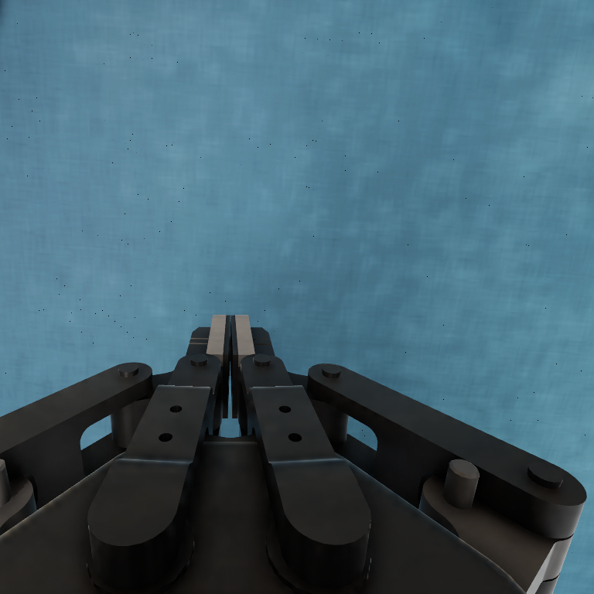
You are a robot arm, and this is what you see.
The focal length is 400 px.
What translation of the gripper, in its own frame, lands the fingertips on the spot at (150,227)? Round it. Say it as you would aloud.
left by two inches / up by one inch / forward by four inches
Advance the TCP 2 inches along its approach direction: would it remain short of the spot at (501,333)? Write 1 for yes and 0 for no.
1
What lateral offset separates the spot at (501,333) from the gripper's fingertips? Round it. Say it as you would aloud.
right by six inches
